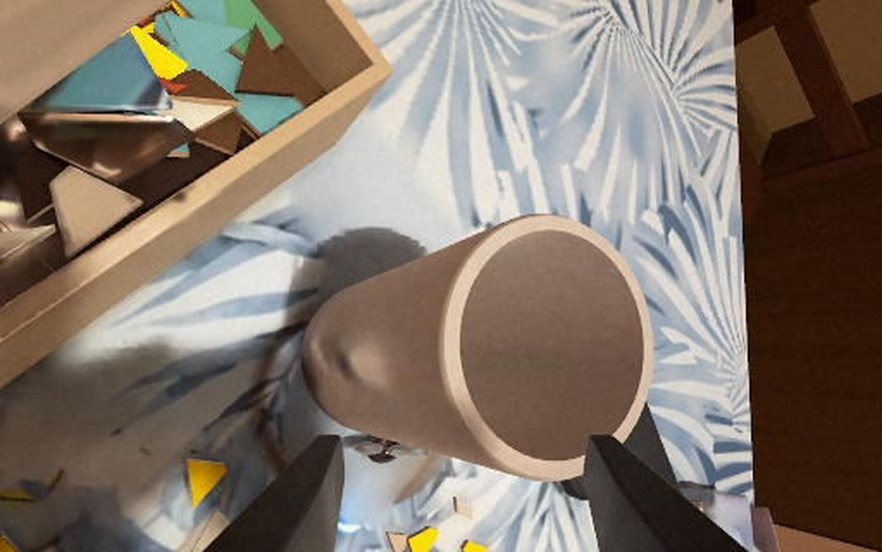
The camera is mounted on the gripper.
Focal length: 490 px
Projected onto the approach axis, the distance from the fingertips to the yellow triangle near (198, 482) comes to 100 mm.
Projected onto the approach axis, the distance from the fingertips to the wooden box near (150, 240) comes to 85 mm.
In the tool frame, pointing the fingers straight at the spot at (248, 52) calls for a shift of 90 mm to the left and 72 mm up.
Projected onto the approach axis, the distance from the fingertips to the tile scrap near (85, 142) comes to 117 mm.
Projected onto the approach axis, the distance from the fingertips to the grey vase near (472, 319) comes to 165 mm.
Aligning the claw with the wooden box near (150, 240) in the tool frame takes 102 mm to the left and 13 mm up.
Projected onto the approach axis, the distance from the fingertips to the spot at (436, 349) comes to 51 mm.
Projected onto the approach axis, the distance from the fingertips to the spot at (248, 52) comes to 170 mm.
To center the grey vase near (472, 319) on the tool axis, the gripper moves 13 mm to the right and 61 mm down.
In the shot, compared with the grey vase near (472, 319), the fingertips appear lower.
